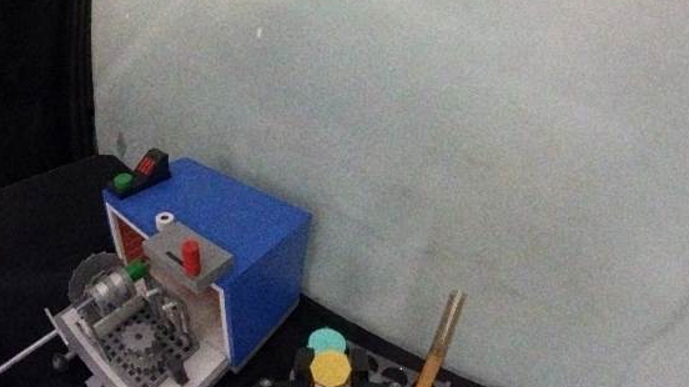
Q: Is the robot's tool lined up with the blue boxy machine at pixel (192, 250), allowing 5 cm of error?
A: no
Q: please estimate depth for the blue boxy machine
A: 22.9 cm
Q: Check: the small gear at pixel (136, 342) lies to the left of the end effector?
A: yes
Q: If we only count the gripper's forward direction, how far is the test tube at pixel (447, 331) from the fingertips?
A: 12.7 cm
Q: How far left or right of the fingertips is the test tube at pixel (447, 331)?
A: 10.0 cm to the right
Q: How much does the wrist need to advance for the fingertips to be even with the small gear at pixel (136, 342)?
A: 11.2 cm
